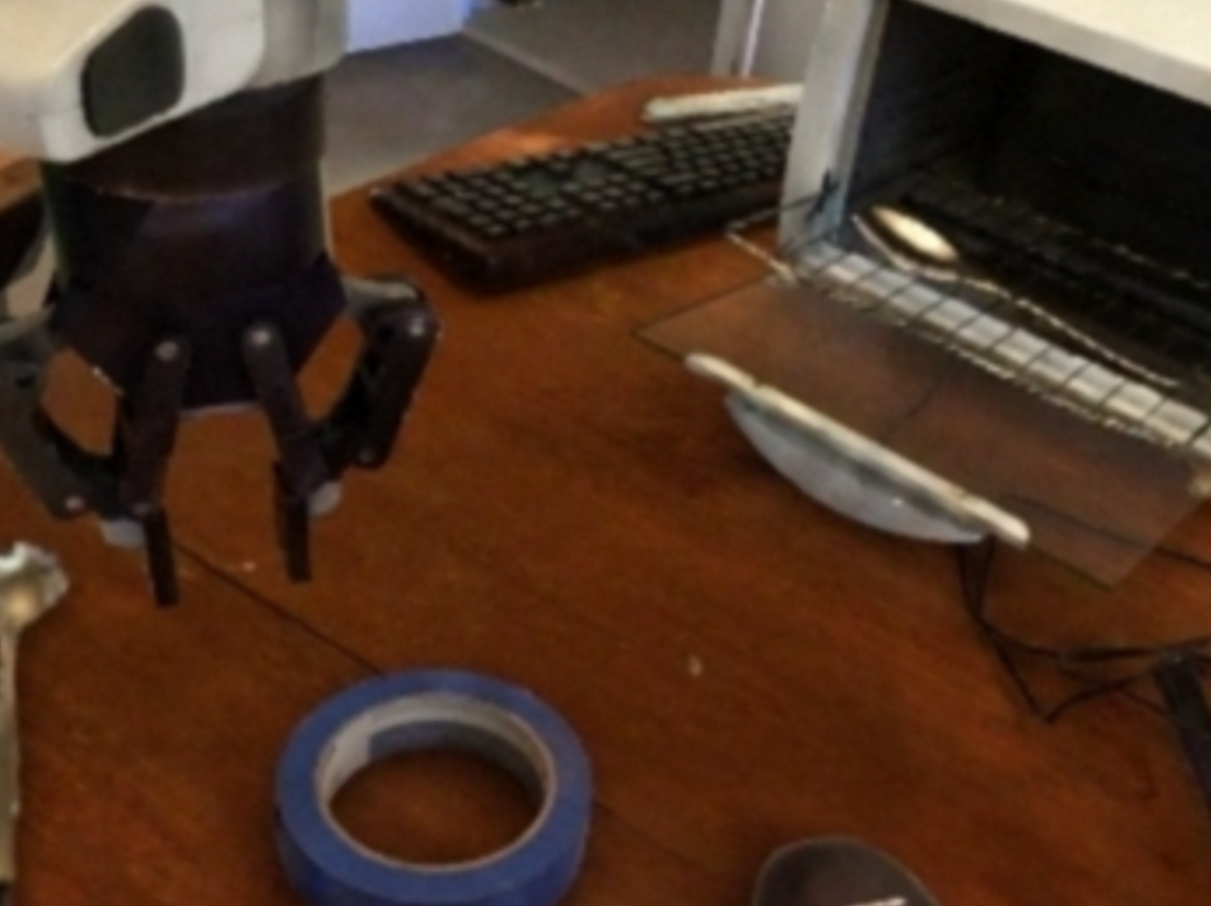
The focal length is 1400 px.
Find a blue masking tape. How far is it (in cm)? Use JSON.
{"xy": [348, 739], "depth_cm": 49.7}
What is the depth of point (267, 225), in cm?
36.5
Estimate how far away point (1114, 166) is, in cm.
91.1
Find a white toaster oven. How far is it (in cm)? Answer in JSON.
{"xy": [1065, 127], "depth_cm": 92.1}
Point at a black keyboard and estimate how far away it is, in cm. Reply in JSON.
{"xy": [544, 218], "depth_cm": 84.1}
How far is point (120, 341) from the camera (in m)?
0.393
